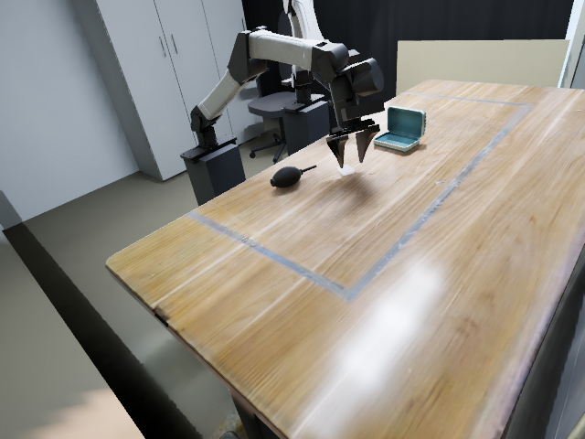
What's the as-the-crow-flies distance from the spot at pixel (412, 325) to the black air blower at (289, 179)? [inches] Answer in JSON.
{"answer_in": 19.0}
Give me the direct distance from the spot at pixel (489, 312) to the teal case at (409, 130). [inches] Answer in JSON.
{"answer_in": 25.9}
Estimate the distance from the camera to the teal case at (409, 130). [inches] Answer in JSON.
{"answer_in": 41.4}
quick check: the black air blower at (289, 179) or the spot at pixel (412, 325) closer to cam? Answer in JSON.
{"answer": "spot at pixel (412, 325)"}
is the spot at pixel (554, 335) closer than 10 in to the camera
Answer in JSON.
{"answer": false}
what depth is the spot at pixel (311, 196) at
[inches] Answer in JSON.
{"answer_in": 34.6}
